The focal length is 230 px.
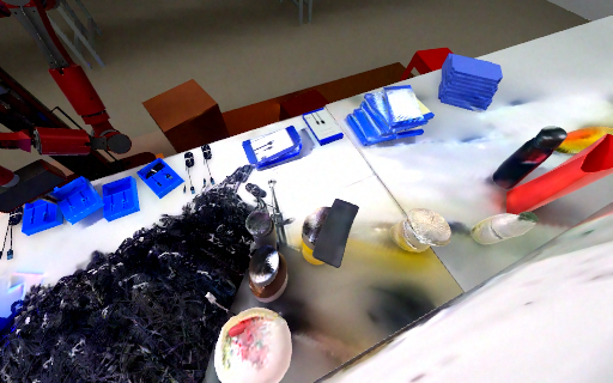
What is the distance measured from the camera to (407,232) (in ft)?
2.163

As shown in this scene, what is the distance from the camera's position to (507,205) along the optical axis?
0.824 metres

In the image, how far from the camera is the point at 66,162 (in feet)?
3.810

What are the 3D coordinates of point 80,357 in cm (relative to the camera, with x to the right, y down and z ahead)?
(-45.2, 33.2, 46.7)

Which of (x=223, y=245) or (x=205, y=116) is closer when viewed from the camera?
(x=223, y=245)

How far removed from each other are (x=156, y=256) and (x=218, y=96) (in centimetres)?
202.1

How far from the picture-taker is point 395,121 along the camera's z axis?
33.80 inches

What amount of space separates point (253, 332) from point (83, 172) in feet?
4.569

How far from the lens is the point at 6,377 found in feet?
1.523

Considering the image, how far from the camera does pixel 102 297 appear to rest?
0.567m

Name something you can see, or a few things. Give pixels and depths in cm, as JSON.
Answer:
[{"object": "brown box", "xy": [189, 126], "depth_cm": 130.8}, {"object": "white container", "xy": [262, 351], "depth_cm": 46.7}, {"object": "blue plastic tray", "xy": [85, 199], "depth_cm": 75.3}]

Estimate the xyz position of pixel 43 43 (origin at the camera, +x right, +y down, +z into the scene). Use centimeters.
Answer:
(-66.2, -37.2, 58.7)

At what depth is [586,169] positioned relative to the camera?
2.388 feet

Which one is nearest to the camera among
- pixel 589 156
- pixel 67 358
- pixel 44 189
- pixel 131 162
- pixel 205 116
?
pixel 67 358

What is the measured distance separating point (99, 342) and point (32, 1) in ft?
2.619

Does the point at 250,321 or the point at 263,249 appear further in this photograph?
the point at 263,249

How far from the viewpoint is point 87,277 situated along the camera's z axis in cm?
59.5

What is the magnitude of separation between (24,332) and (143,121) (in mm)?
1994
